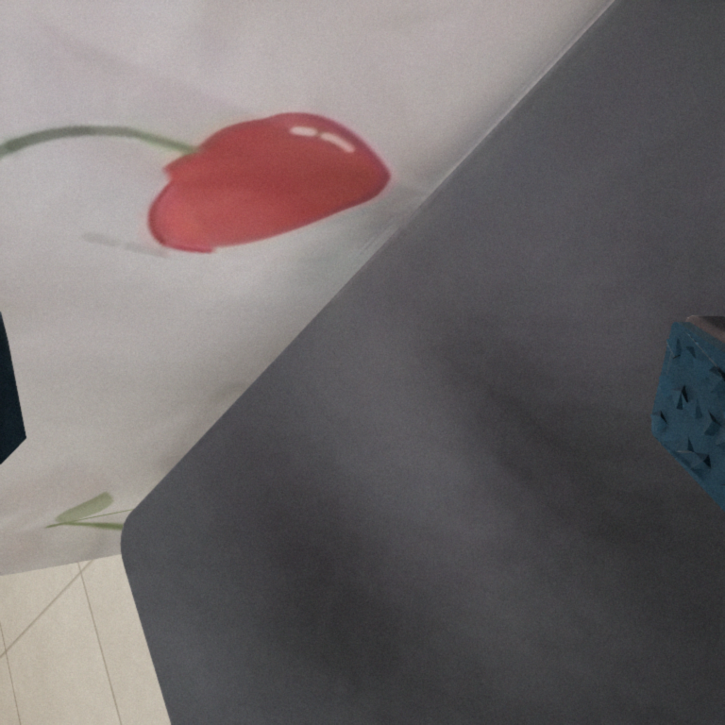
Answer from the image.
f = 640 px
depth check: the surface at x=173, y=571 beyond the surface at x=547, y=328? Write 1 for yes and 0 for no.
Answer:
1
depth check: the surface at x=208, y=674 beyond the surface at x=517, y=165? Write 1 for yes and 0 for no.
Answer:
1
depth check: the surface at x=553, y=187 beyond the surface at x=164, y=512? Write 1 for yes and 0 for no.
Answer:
0
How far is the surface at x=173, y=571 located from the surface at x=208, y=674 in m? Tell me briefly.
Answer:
Just about 0.062 meters.
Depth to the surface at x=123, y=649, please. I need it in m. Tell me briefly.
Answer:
1.740 meters, roughly.
